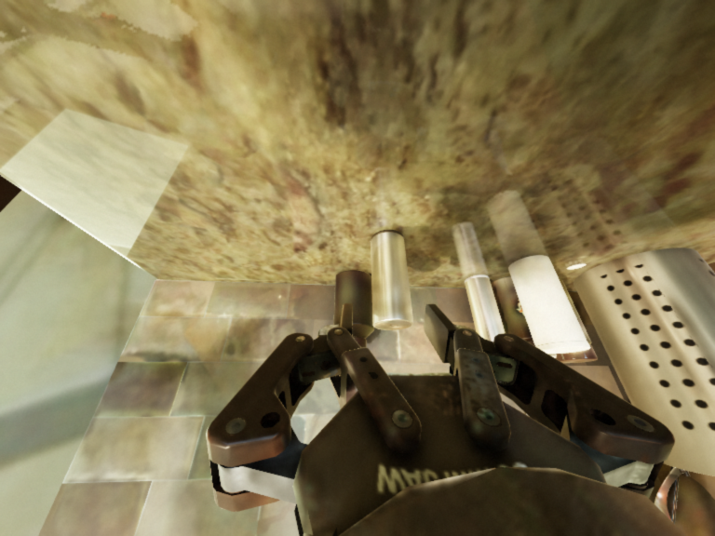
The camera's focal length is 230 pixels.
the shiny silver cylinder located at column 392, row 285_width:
2.9 centimeters
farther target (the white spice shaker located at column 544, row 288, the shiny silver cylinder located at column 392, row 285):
the white spice shaker
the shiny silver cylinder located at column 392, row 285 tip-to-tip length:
8.3 centimeters
